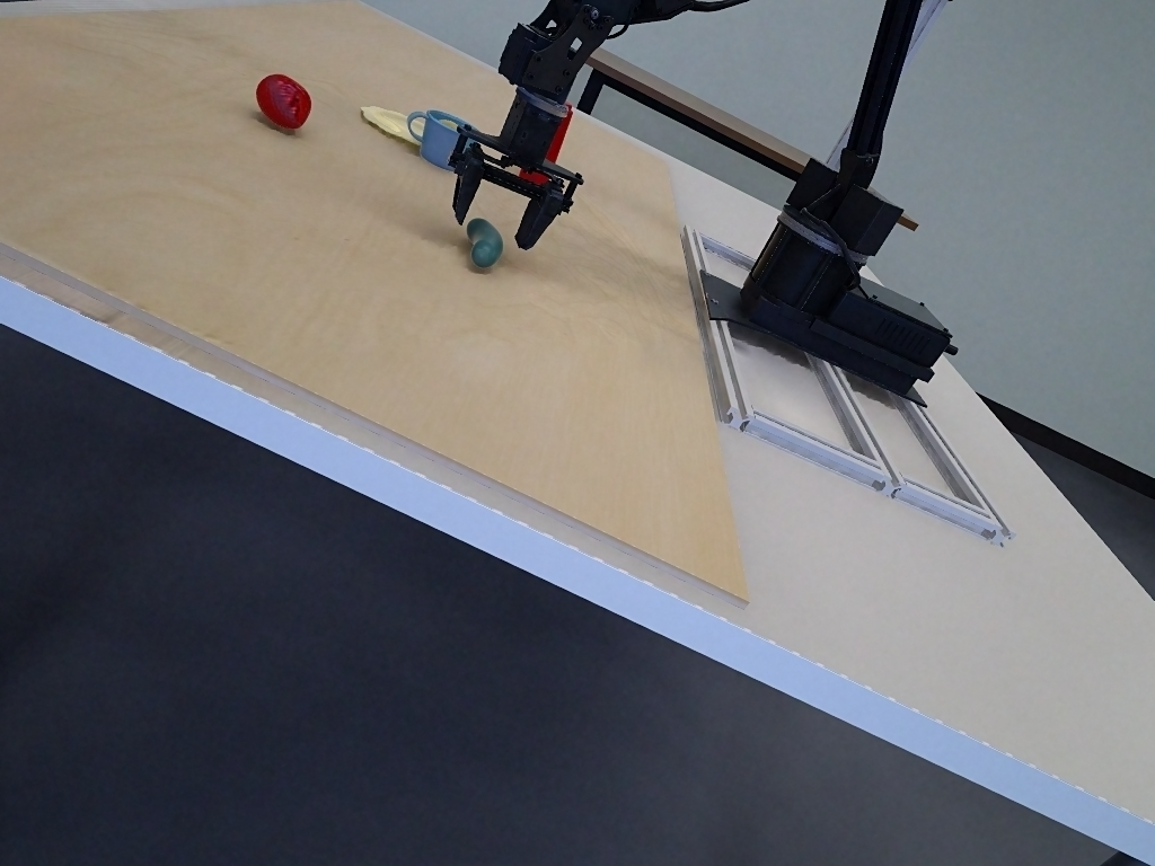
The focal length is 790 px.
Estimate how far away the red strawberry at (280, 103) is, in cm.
65.6
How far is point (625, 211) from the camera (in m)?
0.97
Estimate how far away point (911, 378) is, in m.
0.78
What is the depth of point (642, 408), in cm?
52.0
